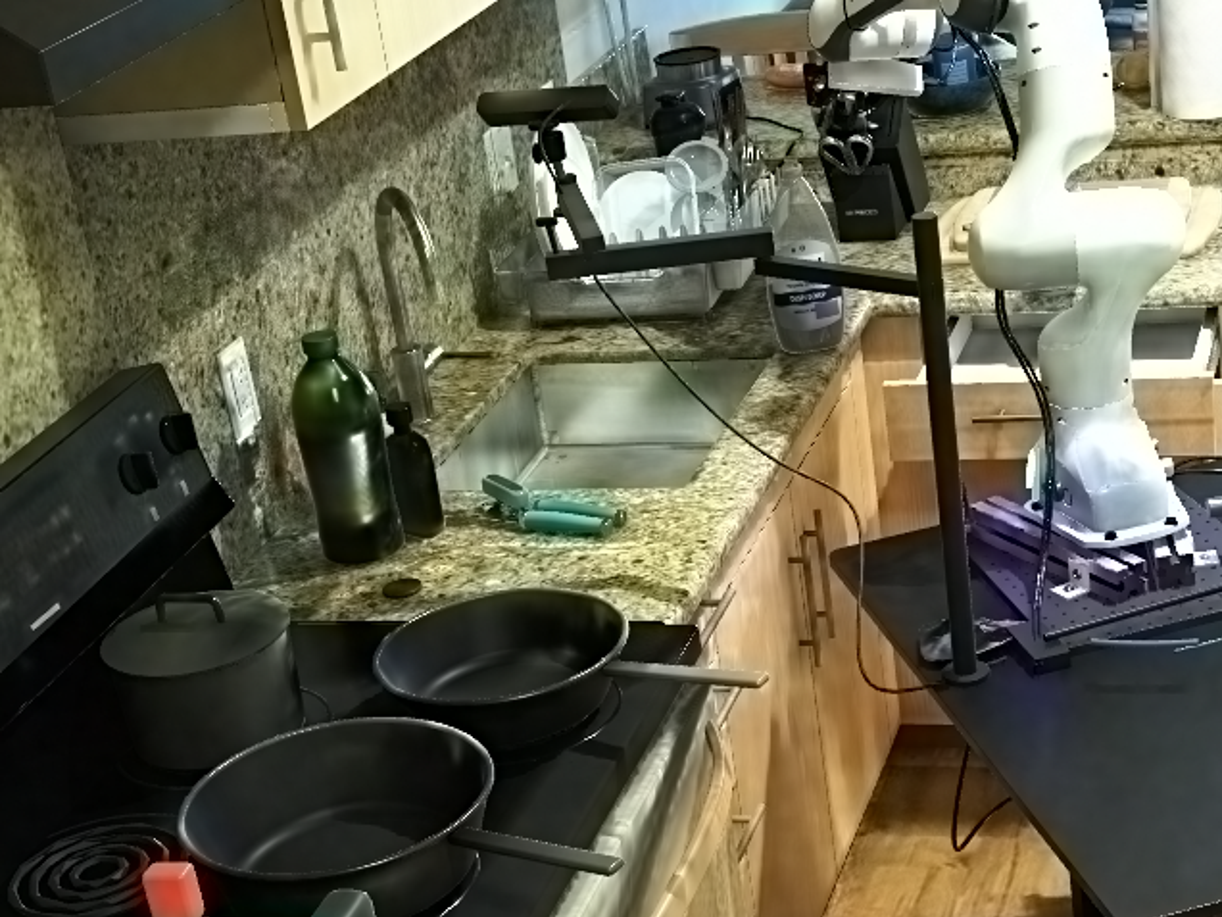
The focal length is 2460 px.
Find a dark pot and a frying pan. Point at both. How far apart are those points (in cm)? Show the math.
Dark pot: pixel (233, 723), depth: about 255.9 cm
Frying pan: pixel (408, 779), depth: about 242.6 cm
Difference in the image plane: about 20.7 cm
Depth difference = 255.9 - 242.6 = 13.3 cm
Distance = sqrt(difference in the image plane^2 + depth difference^2) = sqrt(20.7^2 + 13.3^2) = 24.6 cm
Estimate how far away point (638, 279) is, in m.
3.712
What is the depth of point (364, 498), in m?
3.027
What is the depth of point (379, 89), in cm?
347.9
